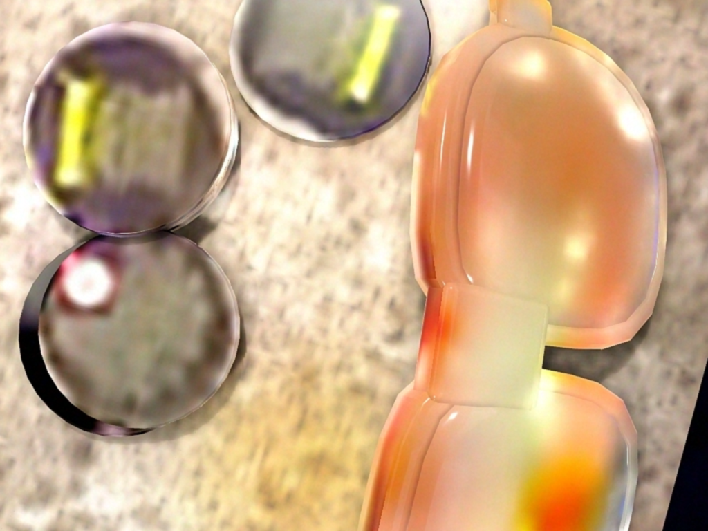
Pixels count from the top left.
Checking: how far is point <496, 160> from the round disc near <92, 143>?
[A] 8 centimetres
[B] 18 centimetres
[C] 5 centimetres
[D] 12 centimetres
A
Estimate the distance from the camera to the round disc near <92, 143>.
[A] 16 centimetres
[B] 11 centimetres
A
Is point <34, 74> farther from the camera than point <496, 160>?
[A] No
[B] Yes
B
